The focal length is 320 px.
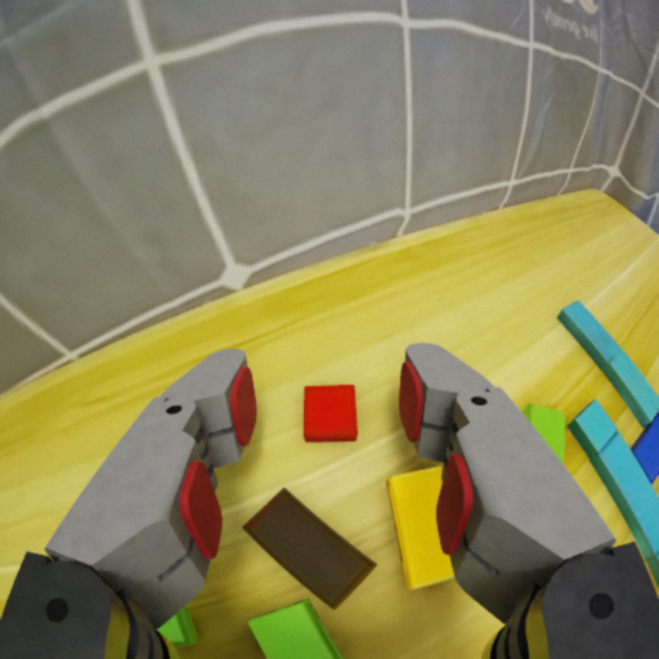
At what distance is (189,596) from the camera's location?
65 millimetres

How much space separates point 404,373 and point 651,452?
0.197 m

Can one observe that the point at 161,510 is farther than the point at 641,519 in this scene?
No

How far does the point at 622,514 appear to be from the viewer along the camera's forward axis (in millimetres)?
120

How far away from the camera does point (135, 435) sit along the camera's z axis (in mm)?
86

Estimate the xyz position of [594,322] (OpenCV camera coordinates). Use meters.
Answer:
(0.216, -0.006, 0.204)

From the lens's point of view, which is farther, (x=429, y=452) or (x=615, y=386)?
(x=615, y=386)

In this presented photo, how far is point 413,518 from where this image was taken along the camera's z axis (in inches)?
5.22

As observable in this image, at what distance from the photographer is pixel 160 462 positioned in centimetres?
7.6

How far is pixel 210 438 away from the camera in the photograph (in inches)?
4.62

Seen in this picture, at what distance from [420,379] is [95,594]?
12.3cm

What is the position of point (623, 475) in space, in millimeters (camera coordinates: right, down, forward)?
(182, 90, 127)

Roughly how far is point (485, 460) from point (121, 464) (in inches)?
3.91

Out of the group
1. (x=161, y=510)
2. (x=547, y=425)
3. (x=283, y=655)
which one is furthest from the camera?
(x=547, y=425)

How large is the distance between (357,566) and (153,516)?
0.103 metres

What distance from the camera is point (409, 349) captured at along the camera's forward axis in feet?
0.488

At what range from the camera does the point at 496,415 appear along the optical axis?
9.2cm
